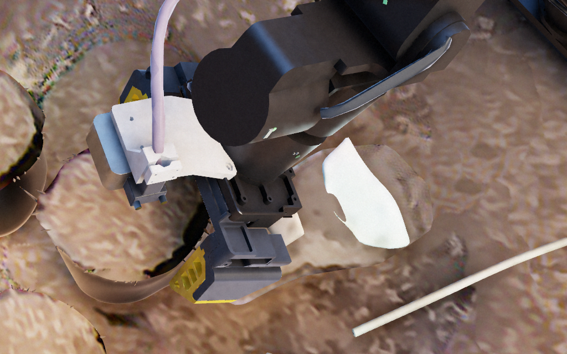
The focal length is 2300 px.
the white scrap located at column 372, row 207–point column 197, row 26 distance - 19 centimeters.
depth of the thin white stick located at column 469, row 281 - 154 centimeters.
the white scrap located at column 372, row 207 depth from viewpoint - 155 centimeters.
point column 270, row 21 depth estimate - 130 centimeters.
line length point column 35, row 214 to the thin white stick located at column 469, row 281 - 30 centimeters.
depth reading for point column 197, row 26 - 163 centimeters.
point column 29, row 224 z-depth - 157 centimeters.
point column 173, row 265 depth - 145 centimeters.
